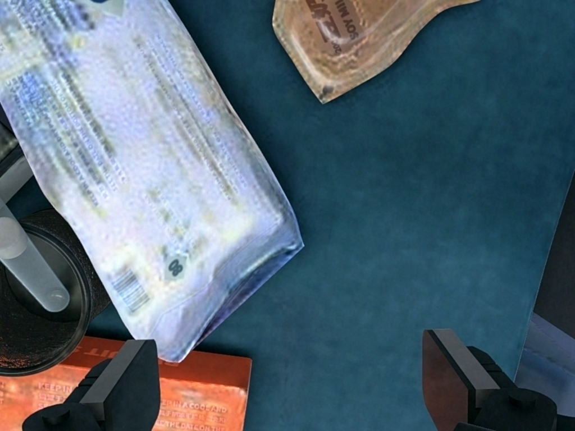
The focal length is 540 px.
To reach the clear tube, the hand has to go left.
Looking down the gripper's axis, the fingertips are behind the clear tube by 5.2 inches.
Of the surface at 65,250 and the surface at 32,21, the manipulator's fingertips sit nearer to the surface at 65,250.
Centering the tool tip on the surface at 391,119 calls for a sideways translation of 2.9 inches right.
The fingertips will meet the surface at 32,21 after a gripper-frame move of 5.8 inches left, 4.9 inches up and 7.3 inches forward.
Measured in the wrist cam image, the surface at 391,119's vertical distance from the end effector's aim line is 2.8 inches up.
